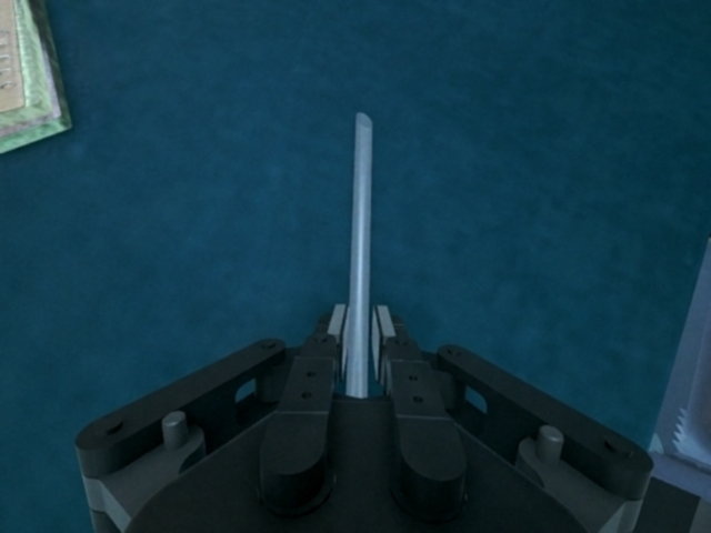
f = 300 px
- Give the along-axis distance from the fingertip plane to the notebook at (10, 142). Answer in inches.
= 2
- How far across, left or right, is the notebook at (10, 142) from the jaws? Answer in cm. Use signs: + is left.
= 22
